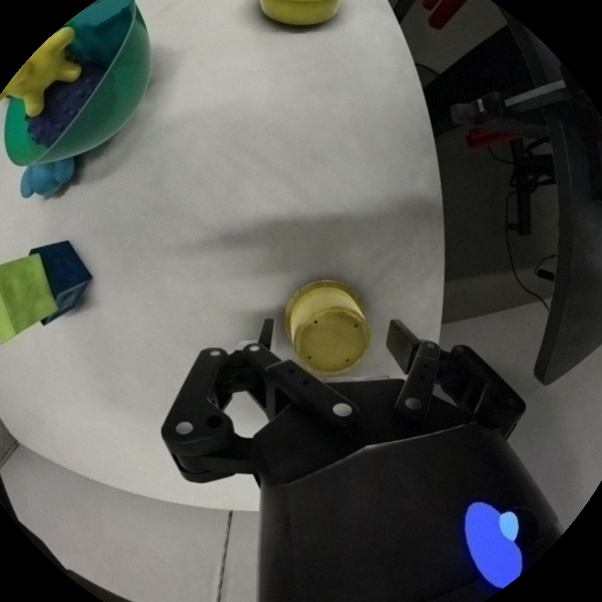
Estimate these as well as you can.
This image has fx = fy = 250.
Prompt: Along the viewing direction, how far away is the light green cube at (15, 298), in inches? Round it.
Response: 4

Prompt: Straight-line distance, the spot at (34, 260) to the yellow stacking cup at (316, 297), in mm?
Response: 238

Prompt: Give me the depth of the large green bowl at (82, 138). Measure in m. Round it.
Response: 0.09

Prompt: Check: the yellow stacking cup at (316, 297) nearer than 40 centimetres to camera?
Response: Yes.

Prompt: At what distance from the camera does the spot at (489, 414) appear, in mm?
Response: 70

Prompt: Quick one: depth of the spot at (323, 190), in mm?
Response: 174

